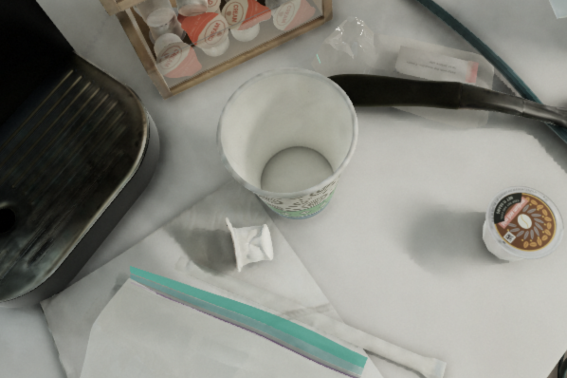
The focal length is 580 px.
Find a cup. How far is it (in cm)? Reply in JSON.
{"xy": [283, 156], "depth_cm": 46.6}
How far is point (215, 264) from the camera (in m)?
0.440
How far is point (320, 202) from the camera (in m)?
0.407
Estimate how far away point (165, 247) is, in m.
0.450
